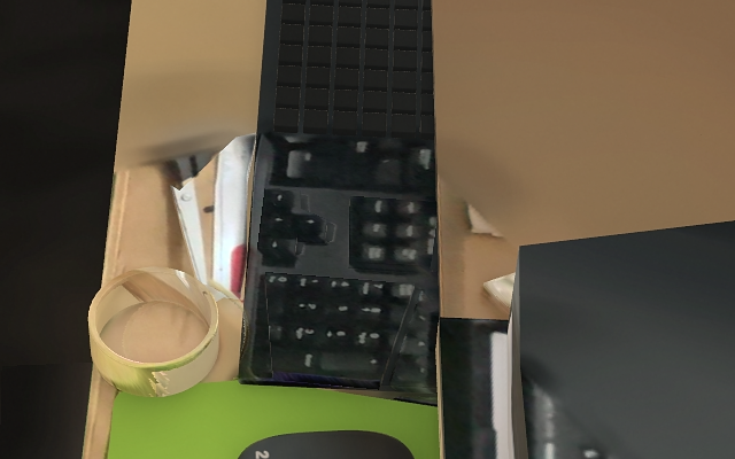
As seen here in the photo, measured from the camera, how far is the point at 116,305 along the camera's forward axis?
1.445m

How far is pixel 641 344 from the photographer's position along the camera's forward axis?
4.210 ft

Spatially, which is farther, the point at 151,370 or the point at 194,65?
the point at 194,65

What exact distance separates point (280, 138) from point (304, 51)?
7.9 centimetres

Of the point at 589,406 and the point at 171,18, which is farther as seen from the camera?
the point at 171,18

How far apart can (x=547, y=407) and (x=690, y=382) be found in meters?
0.080

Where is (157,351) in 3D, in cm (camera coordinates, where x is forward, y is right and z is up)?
(143.5, -12.7, -7.4)

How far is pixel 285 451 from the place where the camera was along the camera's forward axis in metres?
1.358

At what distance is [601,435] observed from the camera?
124.5cm

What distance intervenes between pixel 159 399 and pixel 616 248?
290 millimetres

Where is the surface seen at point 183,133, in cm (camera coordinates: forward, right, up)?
(154.6, -12.0, 6.2)

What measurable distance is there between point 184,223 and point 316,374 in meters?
0.147

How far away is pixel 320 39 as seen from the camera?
1.581 metres

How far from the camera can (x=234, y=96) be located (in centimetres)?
156.8

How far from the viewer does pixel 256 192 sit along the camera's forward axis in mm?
1505

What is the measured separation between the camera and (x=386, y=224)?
1.483 m

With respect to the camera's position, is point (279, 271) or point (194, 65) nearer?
point (279, 271)
